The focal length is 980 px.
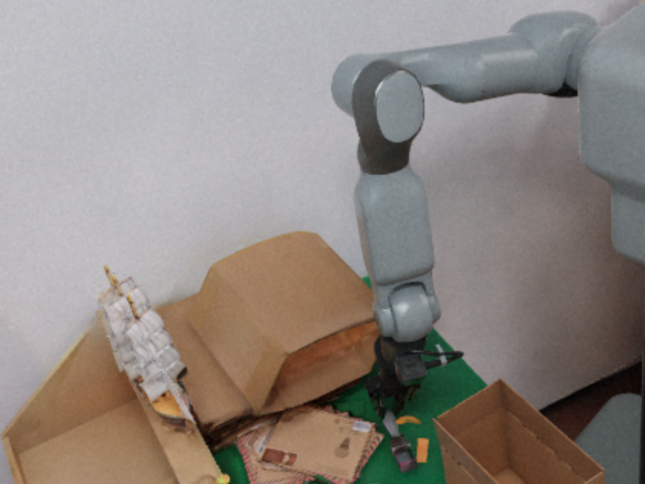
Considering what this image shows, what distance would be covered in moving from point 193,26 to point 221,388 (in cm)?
62.1

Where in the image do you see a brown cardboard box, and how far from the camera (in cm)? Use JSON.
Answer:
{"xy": [546, 481], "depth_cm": 149.6}

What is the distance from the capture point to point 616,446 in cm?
217.7

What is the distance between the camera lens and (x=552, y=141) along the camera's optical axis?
2136 millimetres

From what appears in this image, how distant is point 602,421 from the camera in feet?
7.34

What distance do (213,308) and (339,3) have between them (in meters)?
0.59

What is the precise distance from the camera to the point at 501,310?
92.26 inches

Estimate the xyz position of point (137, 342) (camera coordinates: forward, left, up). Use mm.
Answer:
(1410, 267, -144)

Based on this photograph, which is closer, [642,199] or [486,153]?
[642,199]

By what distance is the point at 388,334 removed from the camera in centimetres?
147.4

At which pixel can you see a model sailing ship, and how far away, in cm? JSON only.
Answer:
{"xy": [123, 304], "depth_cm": 145.1}

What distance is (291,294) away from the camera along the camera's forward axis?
169.8cm

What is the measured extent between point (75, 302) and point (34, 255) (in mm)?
134

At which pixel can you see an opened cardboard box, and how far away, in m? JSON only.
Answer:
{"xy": [304, 337], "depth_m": 1.607}

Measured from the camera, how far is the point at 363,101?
127.5 cm

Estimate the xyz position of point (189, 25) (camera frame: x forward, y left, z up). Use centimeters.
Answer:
(163.2, 22.3, 36.3)

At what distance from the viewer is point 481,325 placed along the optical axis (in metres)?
2.34

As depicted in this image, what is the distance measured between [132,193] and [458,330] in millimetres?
920

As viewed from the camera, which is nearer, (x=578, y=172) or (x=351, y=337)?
(x=351, y=337)

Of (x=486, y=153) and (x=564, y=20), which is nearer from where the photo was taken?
(x=564, y=20)
